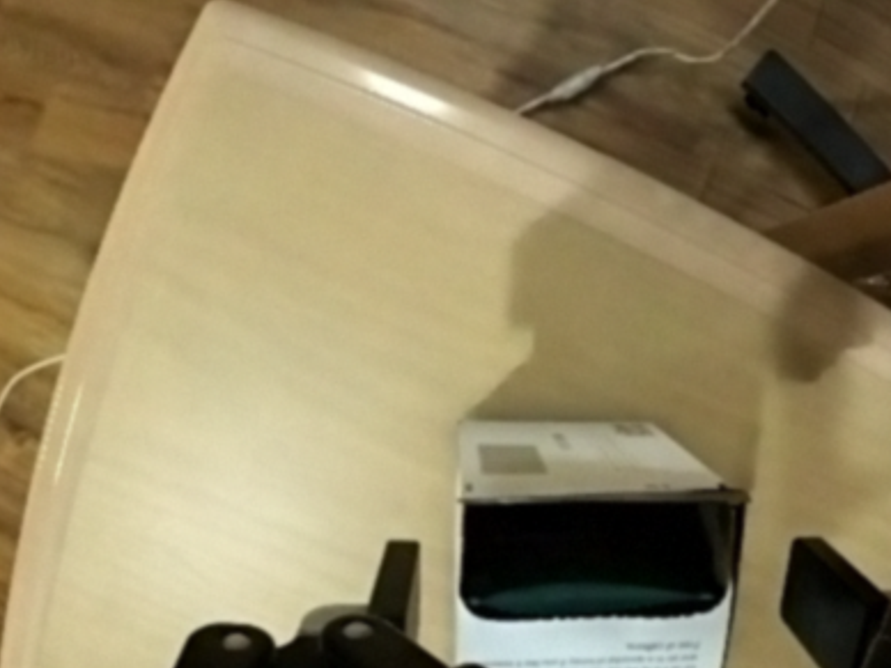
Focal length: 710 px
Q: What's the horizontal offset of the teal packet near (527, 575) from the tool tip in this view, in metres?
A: 0.017 m to the left
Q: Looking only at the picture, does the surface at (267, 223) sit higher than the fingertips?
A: yes
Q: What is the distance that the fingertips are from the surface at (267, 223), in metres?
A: about 0.155 m
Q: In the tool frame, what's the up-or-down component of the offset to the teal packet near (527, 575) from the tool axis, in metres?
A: 0.008 m down
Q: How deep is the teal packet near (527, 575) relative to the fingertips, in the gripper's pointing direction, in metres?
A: about 0.009 m
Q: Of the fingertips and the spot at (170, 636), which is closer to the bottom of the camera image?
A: the spot at (170, 636)
